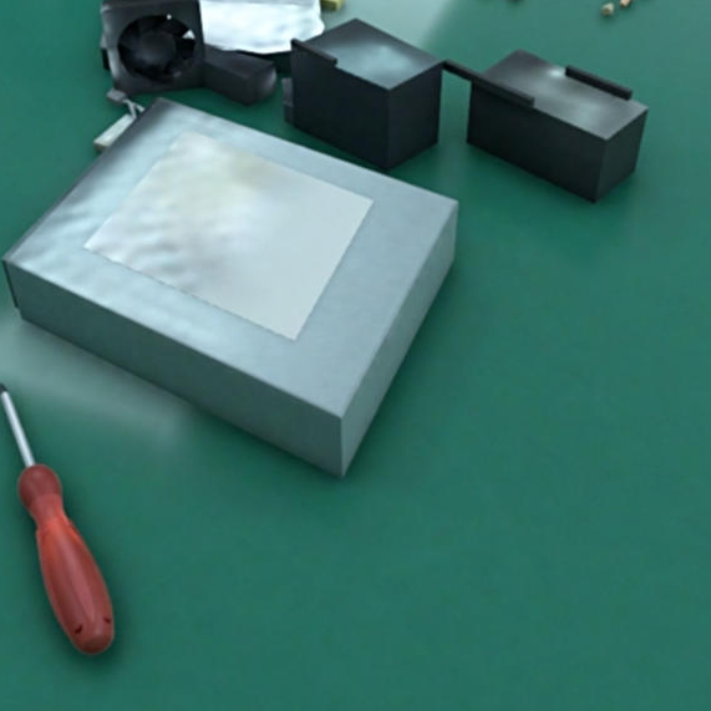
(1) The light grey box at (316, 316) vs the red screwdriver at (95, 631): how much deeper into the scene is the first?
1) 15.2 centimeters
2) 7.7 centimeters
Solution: 2) 7.7 centimeters
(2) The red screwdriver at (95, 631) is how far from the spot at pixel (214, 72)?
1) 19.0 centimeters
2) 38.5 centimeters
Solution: 2) 38.5 centimeters
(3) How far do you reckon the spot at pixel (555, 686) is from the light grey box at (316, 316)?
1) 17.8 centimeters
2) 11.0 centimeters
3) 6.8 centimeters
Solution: 1) 17.8 centimeters
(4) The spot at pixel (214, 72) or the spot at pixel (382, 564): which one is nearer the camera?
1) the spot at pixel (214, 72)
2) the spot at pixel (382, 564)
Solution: 2) the spot at pixel (382, 564)
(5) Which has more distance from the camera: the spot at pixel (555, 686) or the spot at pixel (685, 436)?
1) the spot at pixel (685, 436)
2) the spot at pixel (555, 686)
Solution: 1) the spot at pixel (685, 436)
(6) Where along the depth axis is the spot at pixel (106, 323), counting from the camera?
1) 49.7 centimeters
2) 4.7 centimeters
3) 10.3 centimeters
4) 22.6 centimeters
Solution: 1) 49.7 centimeters
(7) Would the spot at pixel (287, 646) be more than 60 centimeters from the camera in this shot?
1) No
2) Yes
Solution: 1) No
